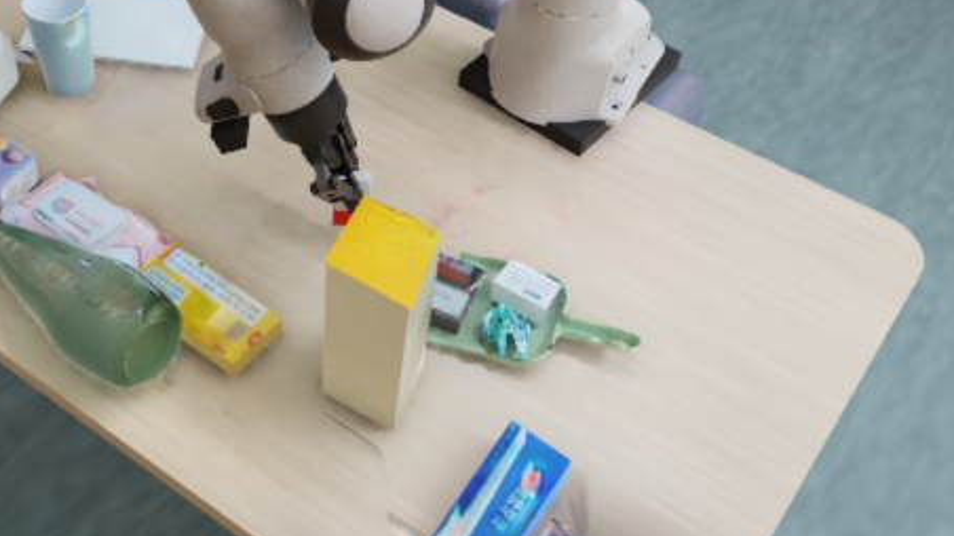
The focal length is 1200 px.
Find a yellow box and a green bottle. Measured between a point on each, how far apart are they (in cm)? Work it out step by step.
Yellow box: at (210, 330), depth ~ 114.5 cm
Green bottle: at (108, 342), depth ~ 105.5 cm
Gap in the image plane ~ 8.2 cm
Depth gap = 114.5 - 105.5 = 9.0 cm
Total distance = sqrt(gap in the image plane**2 + depth gap**2) = sqrt(8.2**2 + 9.0**2) = 12.2 cm
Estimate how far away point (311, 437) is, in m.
1.10
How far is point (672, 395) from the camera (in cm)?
112.7
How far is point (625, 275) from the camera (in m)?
1.22
